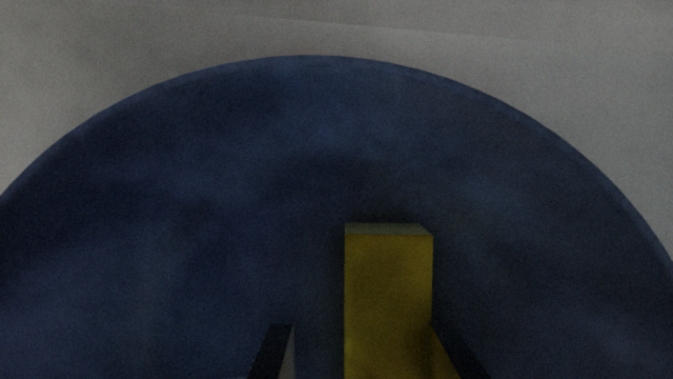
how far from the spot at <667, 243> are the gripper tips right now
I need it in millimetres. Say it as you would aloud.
One hundred eighteen millimetres.
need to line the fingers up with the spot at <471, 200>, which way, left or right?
Right.
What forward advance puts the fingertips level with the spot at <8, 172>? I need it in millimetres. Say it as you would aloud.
Thirty millimetres.
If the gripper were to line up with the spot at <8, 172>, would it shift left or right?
Left.
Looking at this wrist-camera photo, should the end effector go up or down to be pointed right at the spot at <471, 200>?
Up.
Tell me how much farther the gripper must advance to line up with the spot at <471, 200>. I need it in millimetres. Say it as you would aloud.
Ten millimetres.
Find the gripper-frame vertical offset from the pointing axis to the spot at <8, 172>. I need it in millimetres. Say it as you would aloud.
Up by fifty-four millimetres.
